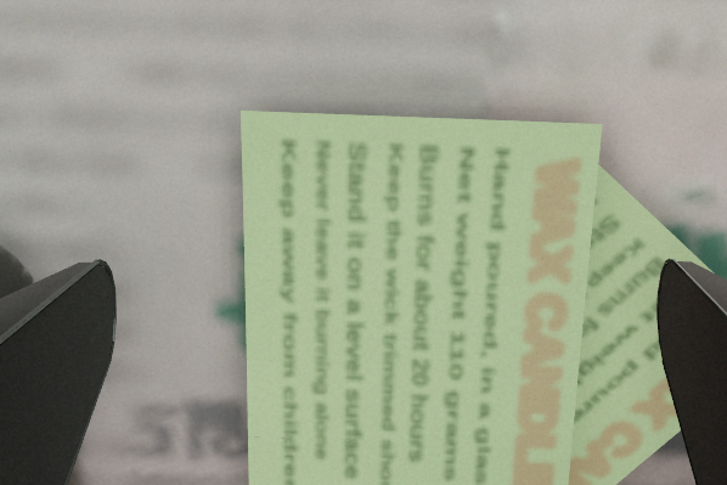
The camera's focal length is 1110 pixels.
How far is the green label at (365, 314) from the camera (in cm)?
10.5
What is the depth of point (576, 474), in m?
0.11
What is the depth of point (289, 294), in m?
0.10
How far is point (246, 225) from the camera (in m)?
0.10
